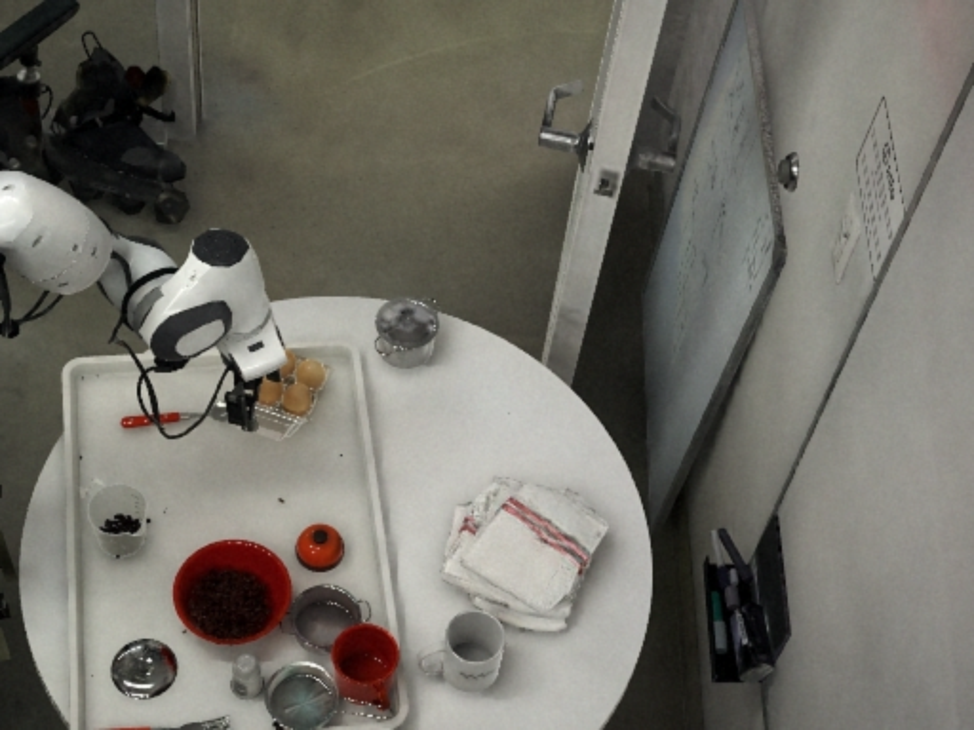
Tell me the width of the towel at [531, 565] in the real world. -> 0.16 meters
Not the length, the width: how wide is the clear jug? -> 0.09 meters
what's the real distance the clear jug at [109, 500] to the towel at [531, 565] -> 0.61 meters
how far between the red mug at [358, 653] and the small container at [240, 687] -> 0.17 meters
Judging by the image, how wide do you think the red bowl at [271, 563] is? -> 0.16 meters
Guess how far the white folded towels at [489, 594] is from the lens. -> 2.53 meters
